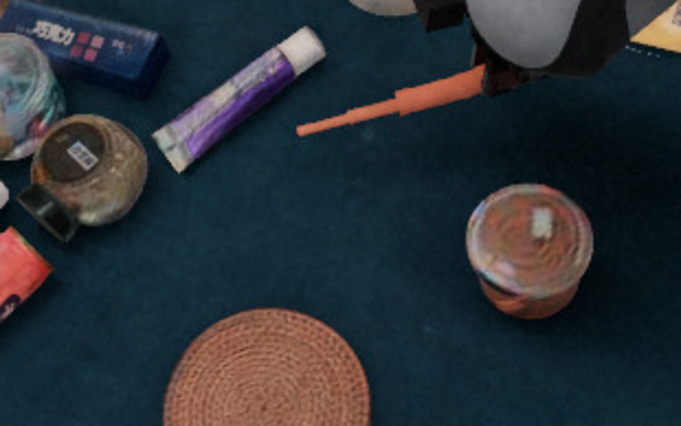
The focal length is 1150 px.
Operator: What depth would a depth sensor at the camera report for the round brown woven coaster at pixel <291, 411>? Give it in centimeters.
Robot: 89.2 cm
Operator: From the purple toothpaste tube at pixel <201, 135>, how far is the point at <121, 200>? Give it in centimeters.
Robot: 9.6 cm
Operator: From the camera, how far is the purple toothpaste tube at pixel <201, 135>? Give it in centimeters.
Robot: 99.7 cm
